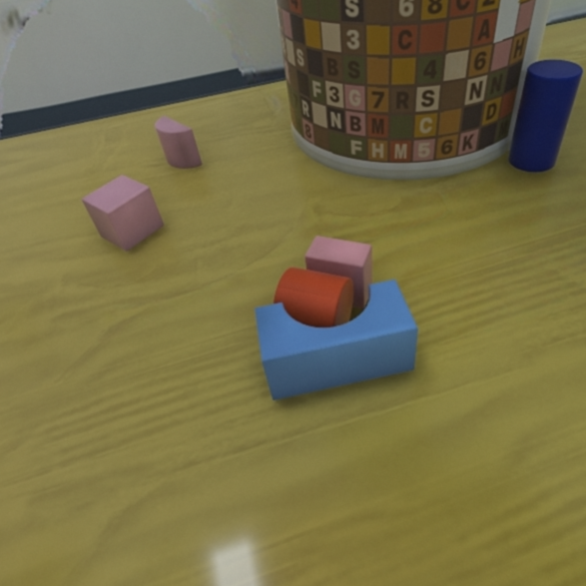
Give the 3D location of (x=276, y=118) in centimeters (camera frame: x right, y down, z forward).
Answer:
(-1.4, -14.2, 37.8)

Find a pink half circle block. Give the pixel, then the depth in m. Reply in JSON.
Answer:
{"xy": [180, 150], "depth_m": 0.327}

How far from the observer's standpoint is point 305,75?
28.5 centimetres

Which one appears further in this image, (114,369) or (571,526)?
(114,369)

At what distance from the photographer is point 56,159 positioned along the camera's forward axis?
373 millimetres

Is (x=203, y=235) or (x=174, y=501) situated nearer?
(x=174, y=501)

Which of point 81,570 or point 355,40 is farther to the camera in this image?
point 355,40

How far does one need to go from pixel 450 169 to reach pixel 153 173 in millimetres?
206

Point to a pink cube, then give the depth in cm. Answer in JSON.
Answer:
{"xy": [137, 213], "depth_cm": 27.3}

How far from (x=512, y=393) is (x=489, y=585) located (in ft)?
0.228

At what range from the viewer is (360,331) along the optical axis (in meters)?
0.180

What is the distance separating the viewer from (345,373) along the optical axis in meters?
0.192

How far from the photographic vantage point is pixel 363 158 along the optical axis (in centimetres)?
29.4

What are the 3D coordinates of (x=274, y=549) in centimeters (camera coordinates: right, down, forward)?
(-0.6, 8.5, 15.9)

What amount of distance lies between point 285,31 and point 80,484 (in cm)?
26.7

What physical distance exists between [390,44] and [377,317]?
0.502 feet

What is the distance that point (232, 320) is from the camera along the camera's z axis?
9.10 inches

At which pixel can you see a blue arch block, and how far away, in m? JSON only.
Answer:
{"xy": [304, 354], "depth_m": 0.179}

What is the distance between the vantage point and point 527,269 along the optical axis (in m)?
0.230

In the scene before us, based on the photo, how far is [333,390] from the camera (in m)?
0.197

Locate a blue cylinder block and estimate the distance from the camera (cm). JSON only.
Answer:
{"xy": [554, 102], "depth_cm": 25.1}
